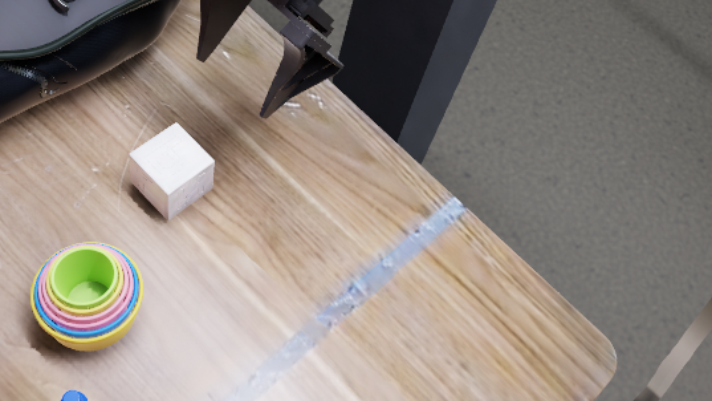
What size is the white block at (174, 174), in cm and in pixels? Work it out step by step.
True span ≈ 7.1 cm
Opposite edges: (149, 140), (194, 201)
Span in pixels = sqrt((194 - 149)^2 + (201 - 140)^2) = 76 px
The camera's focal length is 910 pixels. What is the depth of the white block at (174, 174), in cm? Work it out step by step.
Distance from the camera = focal length * true span / span in pixels = 910 * 7.1 / 76 = 85.0 cm
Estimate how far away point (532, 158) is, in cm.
202.0
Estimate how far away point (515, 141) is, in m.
2.03
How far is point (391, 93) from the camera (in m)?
1.32
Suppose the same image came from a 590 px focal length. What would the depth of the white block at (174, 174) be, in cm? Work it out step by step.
Distance from the camera = focal length * true span / span in pixels = 590 * 7.1 / 76 = 55.1 cm
